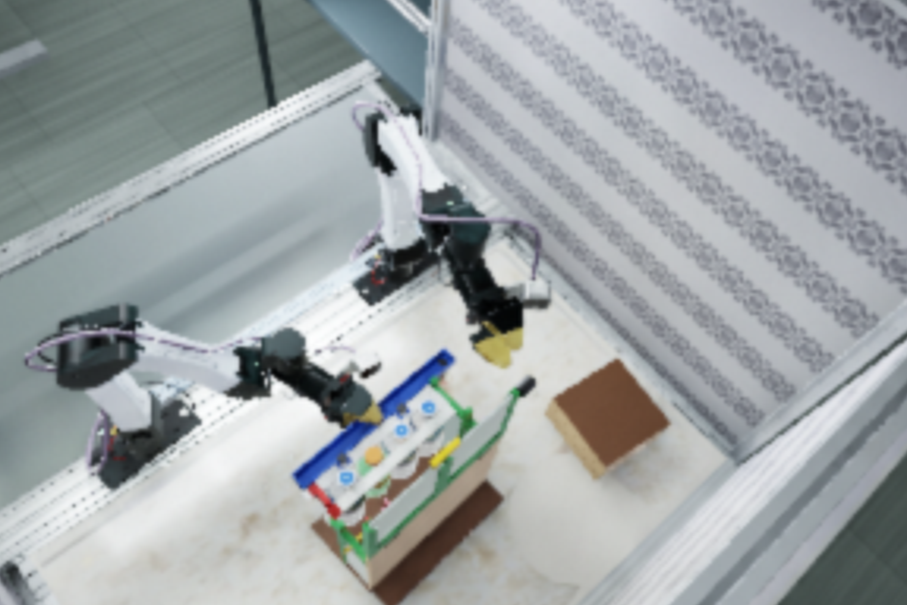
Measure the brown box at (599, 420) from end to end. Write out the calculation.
Physical size ~ 18.8 cm
Edge pixels: (570, 443), (645, 387)
Size in the image = sqrt((645 - 570)**2 + (443 - 387)**2) = 94 px
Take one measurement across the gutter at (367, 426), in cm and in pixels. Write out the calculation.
Physical size ~ 34.4 cm
Edge pixels: (297, 485), (453, 356)
Size in the image = sqrt((453 - 297)**2 + (485 - 356)**2) = 202 px
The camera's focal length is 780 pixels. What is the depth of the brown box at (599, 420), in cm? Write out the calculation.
Distance = focal length * physical size / size in the image = 780 * 18.8 / 94 = 156.0 cm
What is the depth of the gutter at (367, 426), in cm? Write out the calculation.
Distance = focal length * physical size / size in the image = 780 * 34.4 / 202 = 132.8 cm
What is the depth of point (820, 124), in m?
1.071
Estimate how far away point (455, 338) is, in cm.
164.7
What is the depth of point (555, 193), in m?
1.648
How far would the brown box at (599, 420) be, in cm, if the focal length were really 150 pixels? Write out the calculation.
Distance = focal length * physical size / size in the image = 150 * 18.8 / 94 = 30.0 cm
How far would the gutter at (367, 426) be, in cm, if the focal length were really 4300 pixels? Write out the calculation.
Distance = focal length * physical size / size in the image = 4300 * 34.4 / 202 = 732.3 cm
